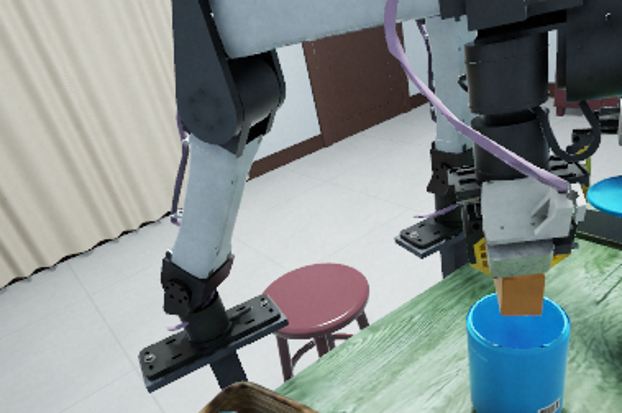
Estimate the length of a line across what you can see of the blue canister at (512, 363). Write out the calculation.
Physical size ≈ 9.0 cm
Edges: (468, 360), (565, 367)
Apparent size = √((565 − 468)² + (367 − 360)²) = 97 px
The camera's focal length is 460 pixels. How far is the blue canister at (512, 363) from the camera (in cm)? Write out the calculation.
Distance from the camera = focal length × physical size / apparent size = 460 × 9.0 / 97 = 42.7 cm
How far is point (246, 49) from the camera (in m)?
0.375
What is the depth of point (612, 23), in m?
0.287
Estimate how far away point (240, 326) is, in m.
0.672
